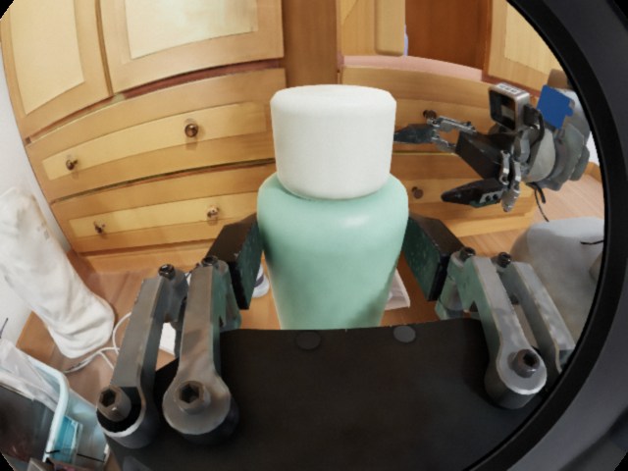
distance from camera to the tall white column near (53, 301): 36 centimeters.
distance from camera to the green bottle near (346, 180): 8 centimeters.
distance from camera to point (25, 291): 31 centimeters.
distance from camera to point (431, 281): 8 centimeters.
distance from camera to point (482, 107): 50 centimeters.
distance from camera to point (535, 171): 22 centimeters.
